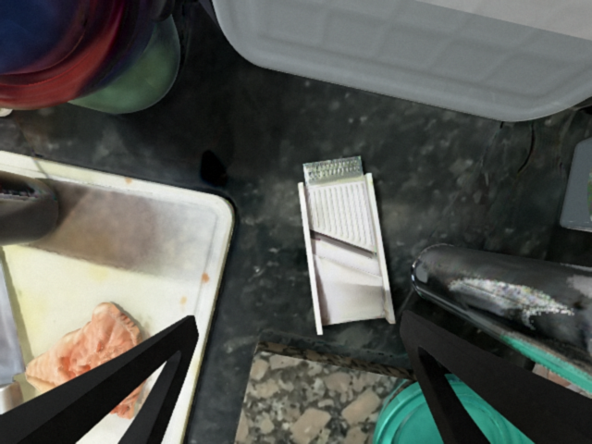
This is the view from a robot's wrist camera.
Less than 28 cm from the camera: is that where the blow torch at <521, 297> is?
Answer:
yes
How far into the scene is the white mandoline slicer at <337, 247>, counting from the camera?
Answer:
Somewhere near 24.2 cm.
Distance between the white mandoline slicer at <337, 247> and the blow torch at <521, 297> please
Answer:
Around 14.7 cm.
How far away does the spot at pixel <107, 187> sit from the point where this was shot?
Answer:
Roughly 24.1 cm from the viewpoint.
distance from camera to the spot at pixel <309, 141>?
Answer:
Close to 25.1 cm.
